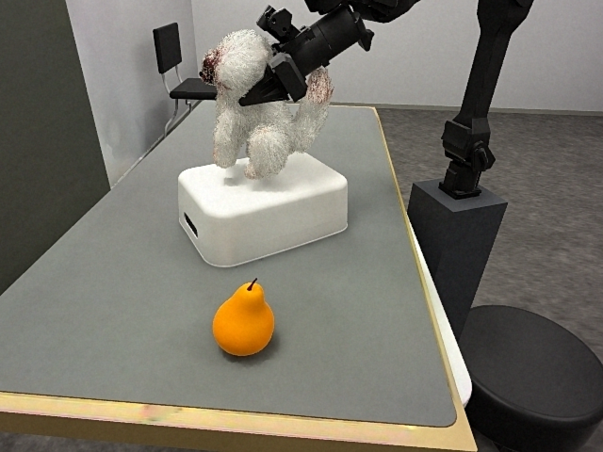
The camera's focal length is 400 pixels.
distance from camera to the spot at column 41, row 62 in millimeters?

1545 millimeters

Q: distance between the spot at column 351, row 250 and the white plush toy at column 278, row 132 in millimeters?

233 millimeters

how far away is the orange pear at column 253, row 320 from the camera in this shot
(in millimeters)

459 millimeters

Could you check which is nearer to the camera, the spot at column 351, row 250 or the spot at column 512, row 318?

the spot at column 351, row 250

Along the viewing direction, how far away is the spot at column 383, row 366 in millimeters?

486 millimeters

